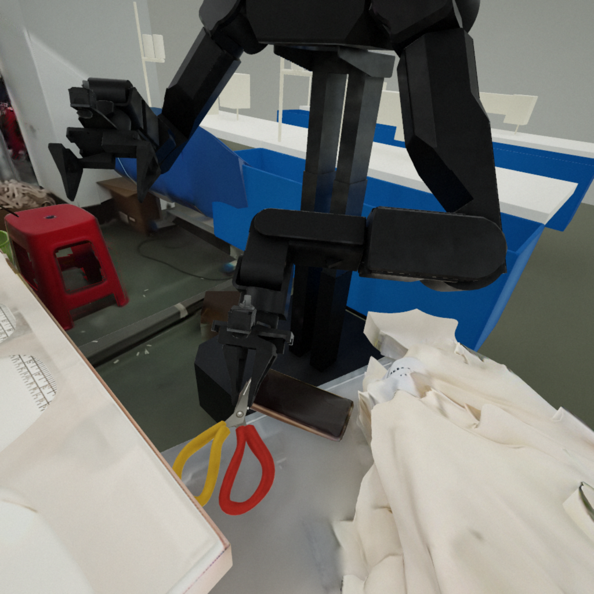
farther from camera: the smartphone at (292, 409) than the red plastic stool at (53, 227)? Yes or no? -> No
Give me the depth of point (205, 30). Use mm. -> 700 mm
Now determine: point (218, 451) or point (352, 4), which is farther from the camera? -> Point (352, 4)
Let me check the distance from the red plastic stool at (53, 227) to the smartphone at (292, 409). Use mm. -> 1446 mm
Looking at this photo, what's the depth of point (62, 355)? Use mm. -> 390 mm
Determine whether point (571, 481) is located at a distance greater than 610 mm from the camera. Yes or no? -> No
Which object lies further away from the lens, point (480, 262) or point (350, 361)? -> Point (350, 361)
